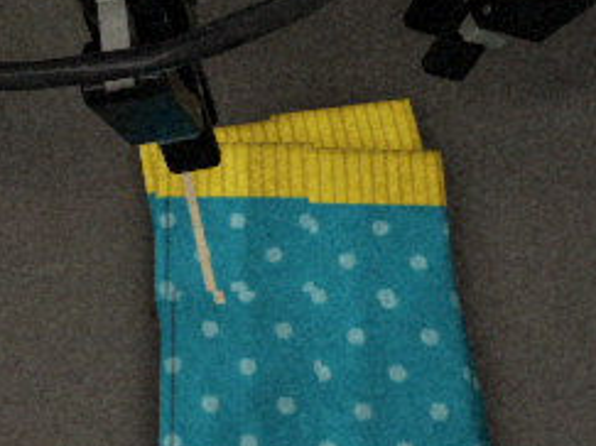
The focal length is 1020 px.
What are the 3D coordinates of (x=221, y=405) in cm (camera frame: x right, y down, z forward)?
(-3.7, 8.6, 49.4)

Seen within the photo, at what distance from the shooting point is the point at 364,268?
527 mm

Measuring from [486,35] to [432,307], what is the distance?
14.6 centimetres

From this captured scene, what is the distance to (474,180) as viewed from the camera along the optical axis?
0.572 metres

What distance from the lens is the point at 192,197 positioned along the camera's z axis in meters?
0.527

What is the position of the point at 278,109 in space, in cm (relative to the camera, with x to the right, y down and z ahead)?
(-1.1, -6.4, 57.0)

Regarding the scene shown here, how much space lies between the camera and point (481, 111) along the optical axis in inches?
23.09

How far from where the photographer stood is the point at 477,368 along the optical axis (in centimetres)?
53.6

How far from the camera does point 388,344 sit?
515 millimetres

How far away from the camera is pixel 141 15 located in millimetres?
318

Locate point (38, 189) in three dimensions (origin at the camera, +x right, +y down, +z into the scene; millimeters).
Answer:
(-139, -17, 535)

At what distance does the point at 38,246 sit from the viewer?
525mm

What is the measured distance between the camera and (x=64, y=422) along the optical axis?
0.498 meters
